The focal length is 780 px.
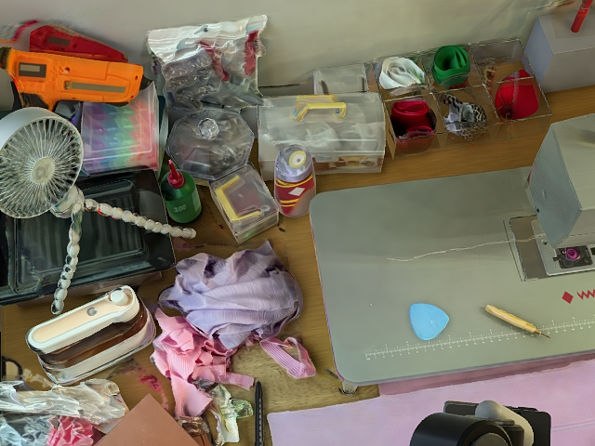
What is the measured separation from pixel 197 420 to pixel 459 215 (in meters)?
0.420

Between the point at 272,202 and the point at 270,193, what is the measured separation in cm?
1.4

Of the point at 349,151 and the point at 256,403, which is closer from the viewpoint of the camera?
the point at 256,403

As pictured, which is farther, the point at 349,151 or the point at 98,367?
the point at 349,151

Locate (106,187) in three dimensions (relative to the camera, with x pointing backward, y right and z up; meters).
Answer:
(-1.010, -0.248, 0.047)

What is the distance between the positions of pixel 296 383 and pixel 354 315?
0.130m

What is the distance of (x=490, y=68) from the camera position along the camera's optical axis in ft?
3.960

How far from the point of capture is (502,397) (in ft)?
3.199

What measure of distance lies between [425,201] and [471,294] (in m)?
0.137

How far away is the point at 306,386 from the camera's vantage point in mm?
988

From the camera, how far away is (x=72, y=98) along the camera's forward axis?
3.235ft

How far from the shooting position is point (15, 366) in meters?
1.003

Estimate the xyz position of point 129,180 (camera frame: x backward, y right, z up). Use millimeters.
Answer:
(-1025, -221, 56)

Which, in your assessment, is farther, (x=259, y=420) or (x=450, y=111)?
(x=450, y=111)

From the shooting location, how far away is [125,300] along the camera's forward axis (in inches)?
36.83

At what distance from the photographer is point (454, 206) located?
1.001 m

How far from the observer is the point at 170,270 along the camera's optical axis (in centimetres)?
106.1

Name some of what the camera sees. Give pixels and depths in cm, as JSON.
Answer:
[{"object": "small clear box", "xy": [251, 201], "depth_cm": 105.7}, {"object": "mini iron", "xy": [77, 345], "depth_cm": 94.4}, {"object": "grey extension table", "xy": [417, 212], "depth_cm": 99.7}, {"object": "white tripod fan", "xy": [39, 140], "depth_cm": 83.7}, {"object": "crumpled lilac cloth", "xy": [257, 308], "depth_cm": 97.5}, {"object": "clear octagonal lid", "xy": [218, 147], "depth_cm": 106.9}]
